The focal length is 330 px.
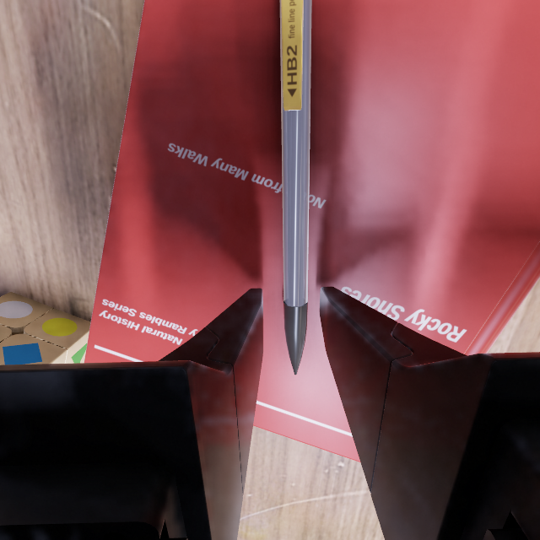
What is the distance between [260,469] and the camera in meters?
0.206

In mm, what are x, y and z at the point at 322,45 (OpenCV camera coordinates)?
(15, -65, 96)

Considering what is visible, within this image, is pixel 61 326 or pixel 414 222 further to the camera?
pixel 61 326

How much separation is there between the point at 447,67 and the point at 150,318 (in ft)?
0.428

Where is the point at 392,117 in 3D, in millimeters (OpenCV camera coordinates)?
(37, -46, 100)

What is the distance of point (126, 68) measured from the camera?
0.448 feet

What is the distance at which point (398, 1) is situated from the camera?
0.091 meters

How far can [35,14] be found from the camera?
133mm

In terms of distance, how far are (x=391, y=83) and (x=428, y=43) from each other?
0.043 feet

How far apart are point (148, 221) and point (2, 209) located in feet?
0.324

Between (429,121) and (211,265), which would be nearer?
(429,121)

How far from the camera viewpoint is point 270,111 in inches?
4.05

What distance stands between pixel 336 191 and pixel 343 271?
0.093 ft

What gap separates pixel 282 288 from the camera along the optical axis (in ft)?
0.402

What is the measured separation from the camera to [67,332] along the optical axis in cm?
16.6

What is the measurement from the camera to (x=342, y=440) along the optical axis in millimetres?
144

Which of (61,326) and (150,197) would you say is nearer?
(150,197)

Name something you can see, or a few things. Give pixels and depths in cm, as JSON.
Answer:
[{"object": "mechanical pencil", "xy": [301, 10], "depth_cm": 8.3}]
